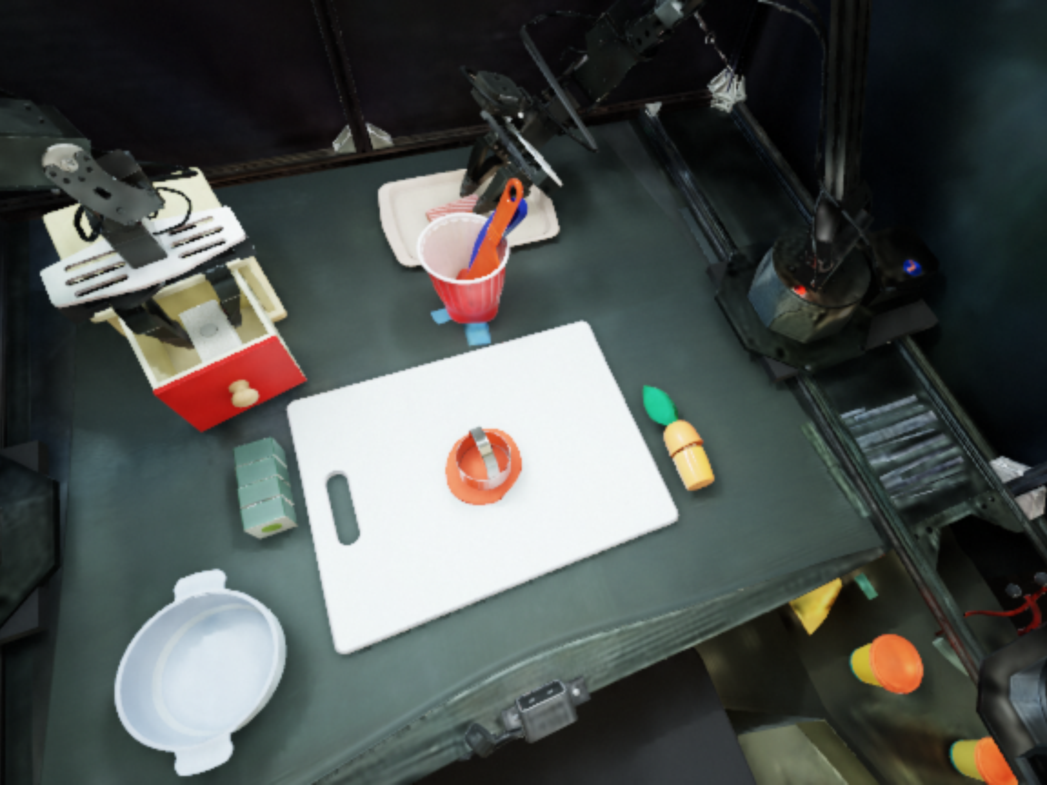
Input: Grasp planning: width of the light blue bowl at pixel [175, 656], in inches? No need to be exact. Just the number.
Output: 5
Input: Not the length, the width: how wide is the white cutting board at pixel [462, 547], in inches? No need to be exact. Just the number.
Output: 14
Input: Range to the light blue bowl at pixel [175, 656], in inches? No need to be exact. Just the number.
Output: 20
